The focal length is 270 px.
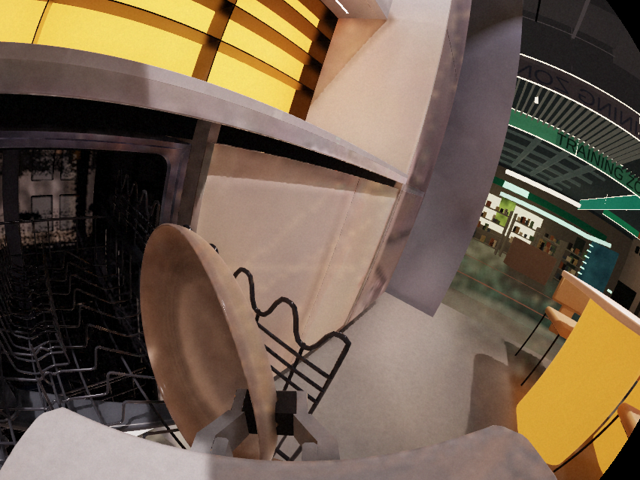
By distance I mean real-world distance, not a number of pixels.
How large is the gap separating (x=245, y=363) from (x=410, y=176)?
111.7 cm

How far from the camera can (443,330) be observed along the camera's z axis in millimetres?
1700

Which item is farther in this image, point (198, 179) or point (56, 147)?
point (198, 179)

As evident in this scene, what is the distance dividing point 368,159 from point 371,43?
822 millimetres

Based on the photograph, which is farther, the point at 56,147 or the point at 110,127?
the point at 110,127

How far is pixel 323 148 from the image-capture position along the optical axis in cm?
46.0

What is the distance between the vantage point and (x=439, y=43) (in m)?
0.850

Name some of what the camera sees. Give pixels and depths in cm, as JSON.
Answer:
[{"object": "dishwasher rack", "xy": [128, 414], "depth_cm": 18.6}, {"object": "cupboard door", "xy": [339, 298], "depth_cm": 98.4}]

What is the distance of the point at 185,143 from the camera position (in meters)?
0.302

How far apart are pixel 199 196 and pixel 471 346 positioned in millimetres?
1946

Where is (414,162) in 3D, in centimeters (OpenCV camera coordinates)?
(40.7, -32.8, 105.8)

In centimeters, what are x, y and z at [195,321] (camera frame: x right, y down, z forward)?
(-9.5, 6.4, 18.3)

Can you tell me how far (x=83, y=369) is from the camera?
0.594 ft

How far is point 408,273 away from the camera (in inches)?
76.15

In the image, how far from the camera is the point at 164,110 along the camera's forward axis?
0.206 m

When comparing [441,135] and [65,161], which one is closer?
[65,161]

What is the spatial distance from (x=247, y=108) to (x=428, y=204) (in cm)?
175.3

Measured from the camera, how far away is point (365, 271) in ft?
3.705
